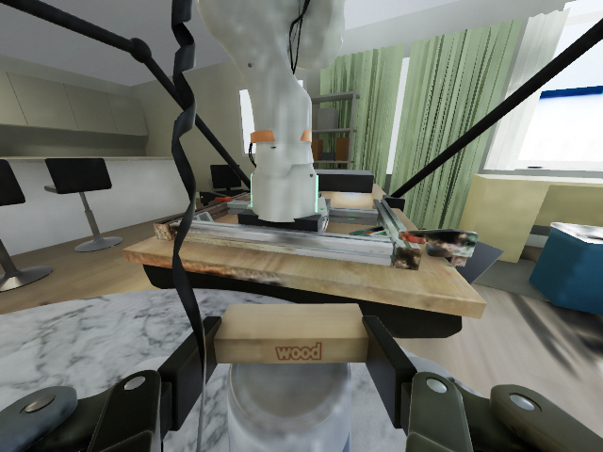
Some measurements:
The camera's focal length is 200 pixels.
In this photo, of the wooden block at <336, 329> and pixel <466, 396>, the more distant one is the wooden block at <336, 329>.
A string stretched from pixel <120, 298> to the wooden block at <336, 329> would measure 0.412 m.
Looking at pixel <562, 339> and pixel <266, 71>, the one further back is pixel <562, 339>.
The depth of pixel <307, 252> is 0.375 m.
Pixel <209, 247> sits 0.412 m from the camera.
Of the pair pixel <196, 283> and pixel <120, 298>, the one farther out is pixel <196, 283>.
